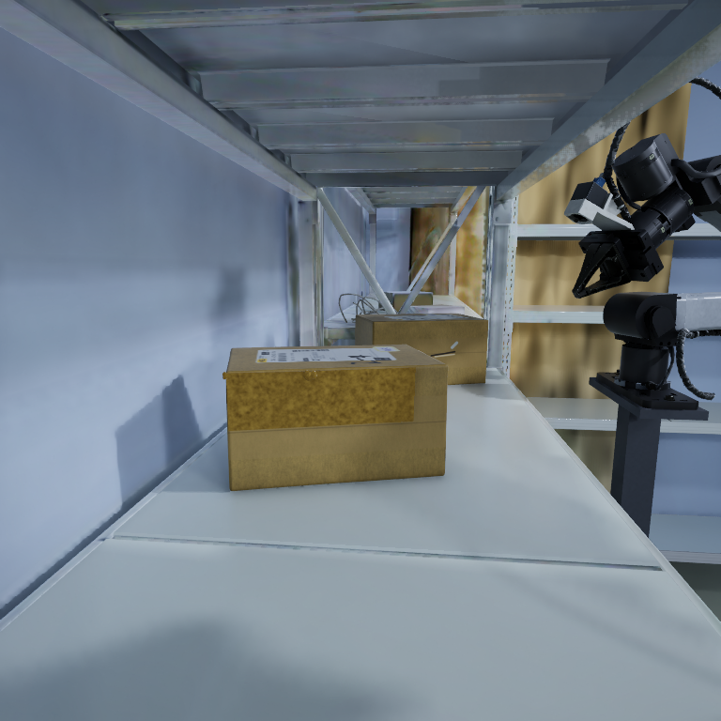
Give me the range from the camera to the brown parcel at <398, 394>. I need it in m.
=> 0.471
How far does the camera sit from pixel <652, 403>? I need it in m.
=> 0.700
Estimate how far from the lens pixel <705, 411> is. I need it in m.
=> 0.690
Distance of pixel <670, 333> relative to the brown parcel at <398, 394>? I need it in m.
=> 0.484
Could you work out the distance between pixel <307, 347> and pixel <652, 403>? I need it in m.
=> 0.460
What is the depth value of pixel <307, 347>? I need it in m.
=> 0.572
